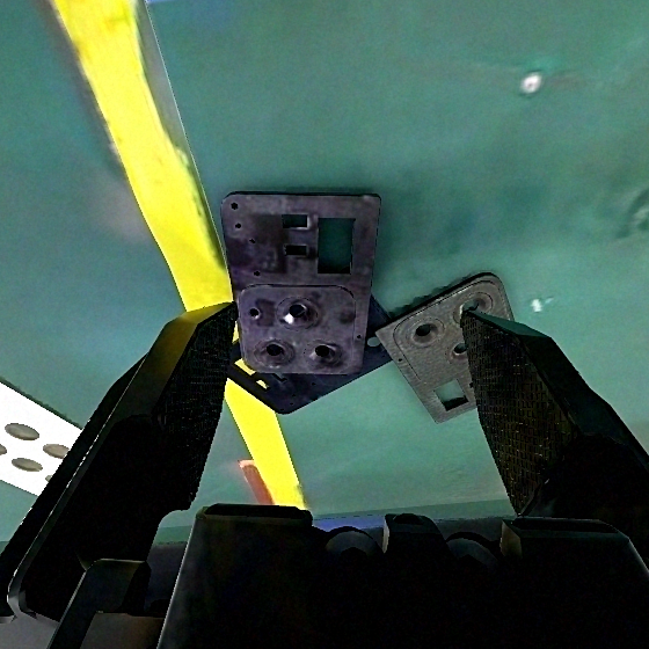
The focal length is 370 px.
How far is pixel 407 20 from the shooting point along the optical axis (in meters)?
0.092

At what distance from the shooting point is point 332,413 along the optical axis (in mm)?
188

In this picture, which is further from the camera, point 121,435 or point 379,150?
point 379,150

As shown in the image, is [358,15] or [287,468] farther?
[287,468]

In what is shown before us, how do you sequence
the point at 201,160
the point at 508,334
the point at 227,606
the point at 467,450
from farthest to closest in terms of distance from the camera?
the point at 467,450 > the point at 201,160 > the point at 508,334 > the point at 227,606

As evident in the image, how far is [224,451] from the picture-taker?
20.5 centimetres

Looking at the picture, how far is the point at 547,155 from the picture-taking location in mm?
114

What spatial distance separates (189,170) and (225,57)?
0.031m

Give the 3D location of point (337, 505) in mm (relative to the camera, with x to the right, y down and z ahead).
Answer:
(9, 128, 254)

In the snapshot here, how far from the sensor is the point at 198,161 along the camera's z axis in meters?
0.110

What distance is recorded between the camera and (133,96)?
0.099 metres

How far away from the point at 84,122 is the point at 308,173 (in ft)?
0.207

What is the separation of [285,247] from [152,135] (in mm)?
49

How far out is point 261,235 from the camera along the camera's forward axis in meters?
0.121

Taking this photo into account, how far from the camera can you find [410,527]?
2.9cm

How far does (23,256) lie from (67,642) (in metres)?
0.136

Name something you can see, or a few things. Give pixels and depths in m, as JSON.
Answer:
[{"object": "grey bracket plate", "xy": [435, 352], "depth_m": 0.155}, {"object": "dark plate", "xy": [327, 325], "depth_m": 0.140}]

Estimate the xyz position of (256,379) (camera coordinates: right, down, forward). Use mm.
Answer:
(-31, 25, 165)
